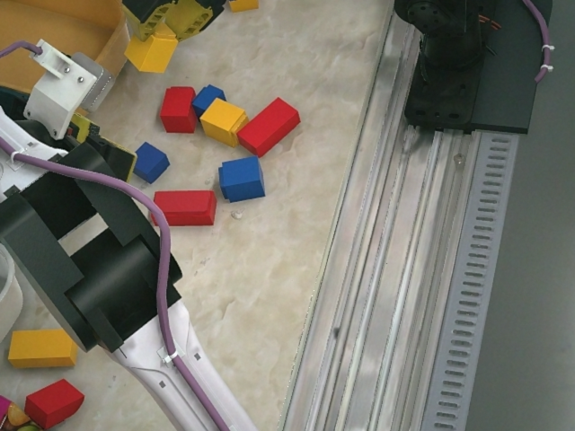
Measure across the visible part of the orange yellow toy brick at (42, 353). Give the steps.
Actual size ≈ 3.7 cm
Endpoints: (42, 329), (43, 367)
Size in pixels = √((43 − 42)² + (367 − 329)²) = 38 px
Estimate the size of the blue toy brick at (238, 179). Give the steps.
Actual size ≈ 4.6 cm
Endpoints: (220, 183), (263, 175)
Size in pixels = √((263 − 220)² + (183 − 175)²) = 44 px
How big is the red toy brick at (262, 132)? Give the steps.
Actual size ≈ 6.8 cm
Endpoints: (245, 148), (292, 106)
Size in pixels = √((292 − 245)² + (148 − 106)²) = 63 px
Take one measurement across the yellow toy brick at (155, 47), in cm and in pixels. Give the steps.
Actual size ≈ 4.5 cm
Endpoints: (131, 36), (171, 55)
Size in pixels = √((171 − 131)² + (55 − 36)²) = 44 px
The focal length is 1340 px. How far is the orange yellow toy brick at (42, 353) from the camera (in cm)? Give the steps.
Distance = focal length × actual size ÷ size in pixels = 1340 × 3.7 ÷ 38 = 130.5 cm
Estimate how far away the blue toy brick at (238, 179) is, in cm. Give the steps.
Distance = focal length × actual size ÷ size in pixels = 1340 × 4.6 ÷ 44 = 140.1 cm
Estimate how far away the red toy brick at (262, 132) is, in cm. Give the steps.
Distance = focal length × actual size ÷ size in pixels = 1340 × 6.8 ÷ 63 = 144.6 cm
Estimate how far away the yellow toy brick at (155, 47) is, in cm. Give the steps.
Distance = focal length × actual size ÷ size in pixels = 1340 × 4.5 ÷ 44 = 137.0 cm
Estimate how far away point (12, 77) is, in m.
1.56
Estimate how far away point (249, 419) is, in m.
1.01
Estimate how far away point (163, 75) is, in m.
1.53
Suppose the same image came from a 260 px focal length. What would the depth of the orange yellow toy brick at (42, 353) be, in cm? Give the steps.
Distance = focal length × actual size ÷ size in pixels = 260 × 3.7 ÷ 38 = 25.3 cm
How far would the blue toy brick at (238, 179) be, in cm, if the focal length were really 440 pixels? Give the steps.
Distance = focal length × actual size ÷ size in pixels = 440 × 4.6 ÷ 44 = 46.0 cm
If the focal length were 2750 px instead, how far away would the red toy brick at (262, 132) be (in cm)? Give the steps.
Distance = focal length × actual size ÷ size in pixels = 2750 × 6.8 ÷ 63 = 296.8 cm
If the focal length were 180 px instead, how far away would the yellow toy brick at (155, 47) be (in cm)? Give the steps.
Distance = focal length × actual size ÷ size in pixels = 180 × 4.5 ÷ 44 = 18.4 cm
